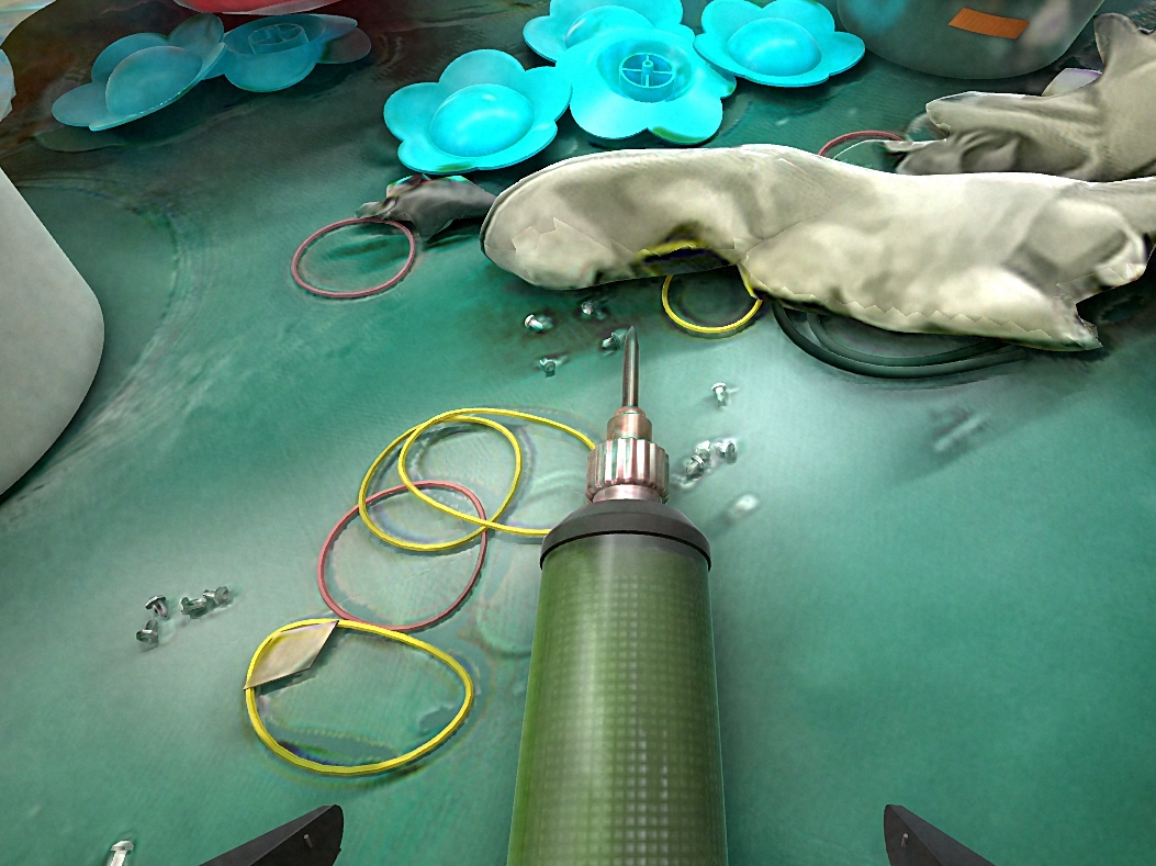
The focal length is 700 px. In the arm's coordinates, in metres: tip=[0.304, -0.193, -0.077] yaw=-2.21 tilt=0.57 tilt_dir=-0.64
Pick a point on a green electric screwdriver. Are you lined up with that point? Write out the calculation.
Green electric screwdriver: pixel (650, 719)
Spot straight below the gripper: (627, 817)
Offset right in the image ~ 0.003 m
Offset up in the image ~ 0.016 m
Image right, in the arm's axes = (cos(yaw), sin(yaw)) = (cos(-2.21), sin(-2.21)) = (-0.597, -0.803)
Image up, in the arm's axes = (-sin(yaw), cos(yaw)) = (0.803, -0.597)
Move = offset right * image right + offset up * image up = 0.003 * (-0.597, -0.803) + 0.016 * (0.803, -0.597) = (0.011, -0.012) m
Target = tip + move = (0.304, -0.193) + (0.011, -0.012) = (0.315, -0.205) m
Distance to move = sqrt(0.011**2 + (-0.012)**2) = 0.016 m
Lined up (within 0.02 m)? 0.016 < 0.02, so yes
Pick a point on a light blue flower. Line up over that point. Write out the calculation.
Light blue flower: pixel (730, 30)
Spot straight below the gripper: (627, 817)
Offset right in the image ~ 0.032 m
Offset up in the image ~ 0.327 m
Image right, in the arm's axes = (cos(yaw), sin(yaw)) = (cos(-2.21), sin(-2.21)) = (-0.597, -0.803)
Image up, in the arm's axes = (-sin(yaw), cos(yaw)) = (0.803, -0.597)
Move = offset right * image right + offset up * image up = 0.032 * (-0.597, -0.803) + 0.327 * (0.803, -0.597) = (0.243, -0.221) m
Target = tip + move = (0.304, -0.193) + (0.243, -0.221) = (0.547, -0.414) m
Distance to move = sqrt(0.243**2 + (-0.221)**2) = 0.328 m
Lined up before the move (within 0.02 m)? 0.328 >= 0.02, so no
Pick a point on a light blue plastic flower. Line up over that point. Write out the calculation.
Light blue plastic flower: pixel (523, 113)
Spot straight below the gripper: (627, 817)
Offset right in the image ~ -0.056 m
Offset up in the image ~ 0.253 m
Image right, in the arm's axes = (cos(yaw), sin(yaw)) = (cos(-2.21), sin(-2.21)) = (-0.597, -0.803)
Image up, in the arm's axes = (-sin(yaw), cos(yaw)) = (0.803, -0.597)
Move = offset right * image right + offset up * image up = -0.056 * (-0.597, -0.803) + 0.253 * (0.803, -0.597) = (0.237, -0.106) m
Target = tip + move = (0.304, -0.193) + (0.237, -0.106) = (0.541, -0.299) m
Distance to move = sqrt(0.237**2 + (-0.106)**2) = 0.260 m
Lined up before the move (within 0.02 m)? 0.260 >= 0.02, so no
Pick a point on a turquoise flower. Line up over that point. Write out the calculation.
Turquoise flower: pixel (136, 69)
Spot straight below the gripper: (627, 817)
Offset right in the image ~ -0.216 m
Offset up in the image ~ 0.272 m
Image right, in the arm's axes = (cos(yaw), sin(yaw)) = (cos(-2.21), sin(-2.21)) = (-0.597, -0.803)
Image up, in the arm's axes = (-sin(yaw), cos(yaw)) = (0.803, -0.597)
Move = offset right * image right + offset up * image up = -0.216 * (-0.597, -0.803) + 0.272 * (0.803, -0.597) = (0.347, 0.011) m
Target = tip + move = (0.304, -0.193) + (0.347, 0.011) = (0.651, -0.182) m
Distance to move = sqrt(0.347**2 + 0.011**2) = 0.347 m
Lined up before the move (within 0.02 m)? 0.347 >= 0.02, so no
